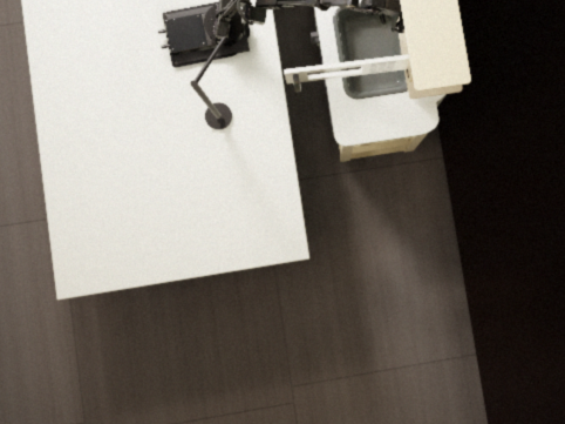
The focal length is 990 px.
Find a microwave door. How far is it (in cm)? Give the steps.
Pixel: (403, 60)
Edges: (286, 81), (406, 65)
Size in the image = sqrt((406 - 286)**2 + (81 - 65)**2) = 121 px
Actual size ~ 26.7 cm
Depth = focal length * actual size / size in the image = 990 * 26.7 / 121 = 218.5 cm
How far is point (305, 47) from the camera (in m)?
3.049
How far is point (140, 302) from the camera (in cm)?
291.1
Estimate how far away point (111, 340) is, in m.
2.891
